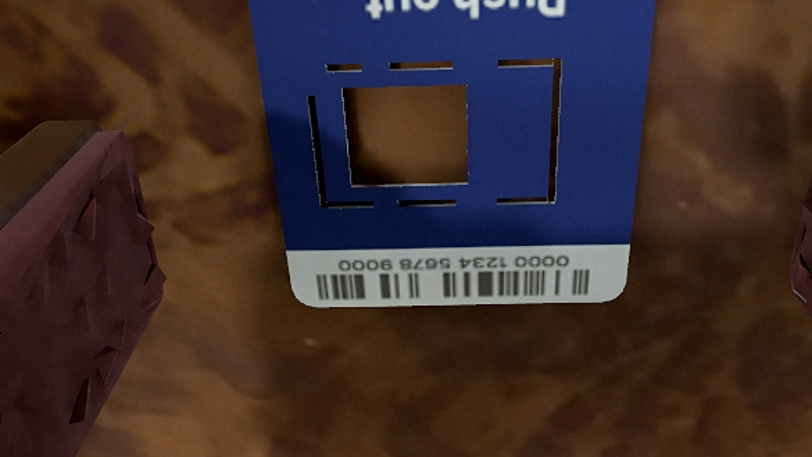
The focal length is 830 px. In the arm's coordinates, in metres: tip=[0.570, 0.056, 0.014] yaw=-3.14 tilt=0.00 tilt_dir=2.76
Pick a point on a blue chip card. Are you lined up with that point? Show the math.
Blue chip card: pixel (571, 229)
Spot straight below the gripper: (468, 107)
Error right in the image ≈ 0.013 m
Error up in the image ≈ -0.017 m
Image right, in the arm's axes = (cos(yaw), sin(yaw)) = (cos(-3.14), sin(-3.14)) = (-1.000, -0.002)
Image up, in the arm's axes = (-sin(yaw), cos(yaw)) = (0.002, -1.000)
Move = error right × image right + error up × image up = 0.013 × (-1.000, -0.002) + (-0.017) × (0.002, -1.000) = (-0.013, 0.017) m
New position = tip + move = (0.570, 0.056) + (-0.013, 0.017) = (0.557, 0.073) m
Distance to move = √((-0.013)² + 0.017²) = 0.021 m
Lined up (within 0.02 m)? 0.021 ≥ 0.02, so no
